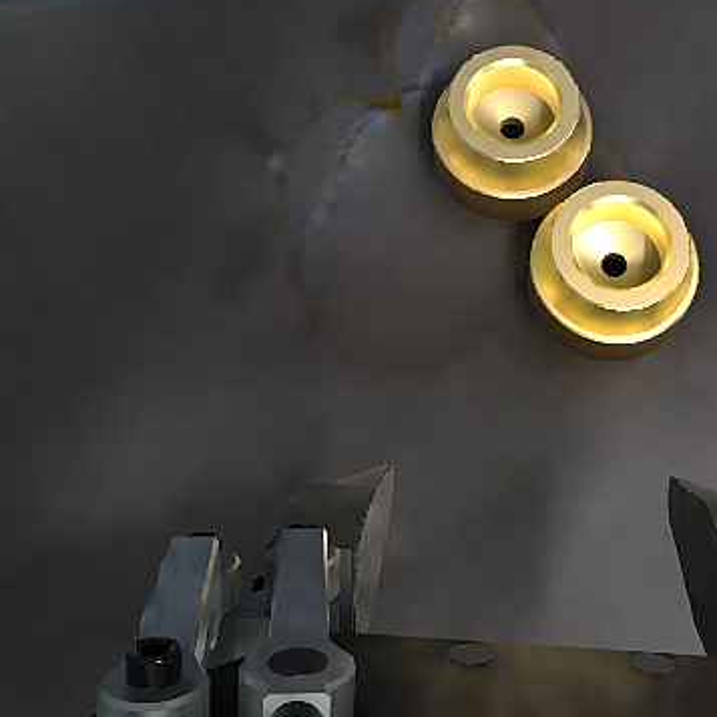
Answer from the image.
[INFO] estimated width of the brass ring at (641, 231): 4.0 cm
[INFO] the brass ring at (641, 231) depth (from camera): 28.5 cm
